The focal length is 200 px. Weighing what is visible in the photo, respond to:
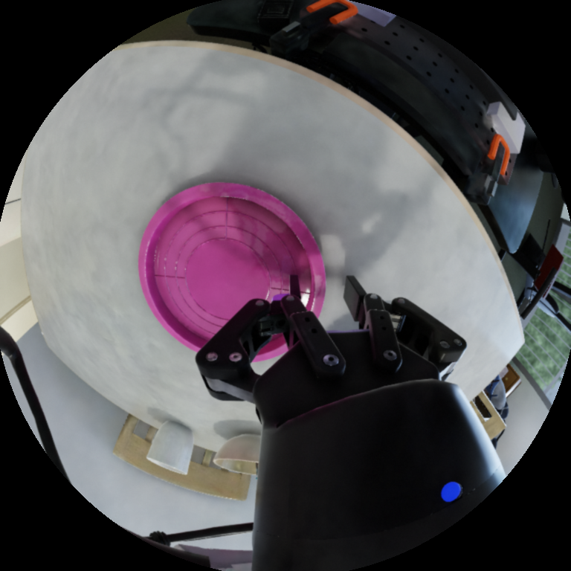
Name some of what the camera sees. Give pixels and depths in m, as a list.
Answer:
- white mug (169, 442): 0.280 m

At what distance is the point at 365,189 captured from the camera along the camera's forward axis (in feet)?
0.47

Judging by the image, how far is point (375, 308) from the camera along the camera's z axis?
0.11m

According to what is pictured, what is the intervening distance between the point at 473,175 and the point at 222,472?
2.791 ft

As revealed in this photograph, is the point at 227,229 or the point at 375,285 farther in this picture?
the point at 375,285

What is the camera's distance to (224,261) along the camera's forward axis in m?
0.17

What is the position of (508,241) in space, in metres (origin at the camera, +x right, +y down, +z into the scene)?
(0.347, -0.069, 0.169)

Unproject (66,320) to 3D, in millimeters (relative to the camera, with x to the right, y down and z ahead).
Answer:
(-435, 70, 224)

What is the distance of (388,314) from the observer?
9.6 centimetres

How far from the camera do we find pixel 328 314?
0.640ft

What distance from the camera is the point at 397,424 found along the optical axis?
2.8 cm

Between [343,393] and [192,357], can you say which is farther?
[192,357]

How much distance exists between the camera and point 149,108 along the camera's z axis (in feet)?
0.34

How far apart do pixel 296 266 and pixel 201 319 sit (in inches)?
4.47

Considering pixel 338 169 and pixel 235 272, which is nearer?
pixel 338 169

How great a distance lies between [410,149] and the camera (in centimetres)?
12.2

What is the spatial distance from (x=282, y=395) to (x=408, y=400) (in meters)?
0.04

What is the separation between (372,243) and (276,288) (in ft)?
0.31
